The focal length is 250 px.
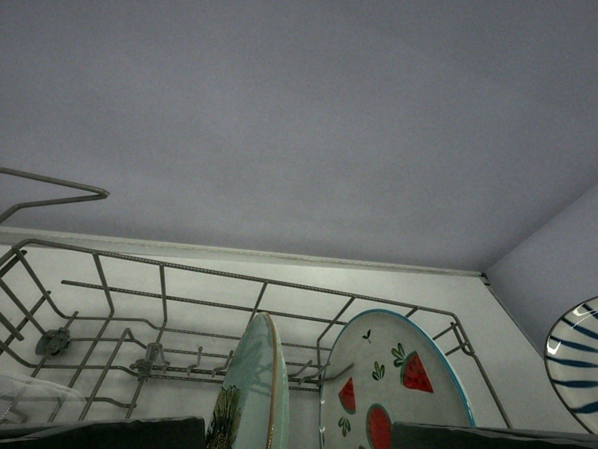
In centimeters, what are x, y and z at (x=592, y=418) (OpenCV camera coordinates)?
(28.2, 18.6, 24.1)

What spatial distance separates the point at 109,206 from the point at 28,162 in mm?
108

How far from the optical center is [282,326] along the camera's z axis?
16.73 inches

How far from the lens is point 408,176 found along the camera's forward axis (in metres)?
0.464

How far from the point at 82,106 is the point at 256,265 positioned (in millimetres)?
350

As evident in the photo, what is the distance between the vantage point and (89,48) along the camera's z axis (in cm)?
27.8

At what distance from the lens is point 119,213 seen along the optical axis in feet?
1.423

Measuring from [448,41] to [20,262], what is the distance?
2.212 ft

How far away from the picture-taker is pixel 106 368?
249 millimetres

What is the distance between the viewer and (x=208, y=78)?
31.4cm

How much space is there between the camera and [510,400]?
45.4cm

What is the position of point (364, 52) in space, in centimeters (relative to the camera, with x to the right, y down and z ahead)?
(8.2, -21.7, 31.7)

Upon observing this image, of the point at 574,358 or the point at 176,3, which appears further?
the point at 574,358

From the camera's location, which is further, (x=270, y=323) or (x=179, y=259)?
(x=179, y=259)

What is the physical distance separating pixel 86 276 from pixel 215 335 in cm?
23.1

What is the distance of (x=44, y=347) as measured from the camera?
285mm

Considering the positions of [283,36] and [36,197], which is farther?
[36,197]
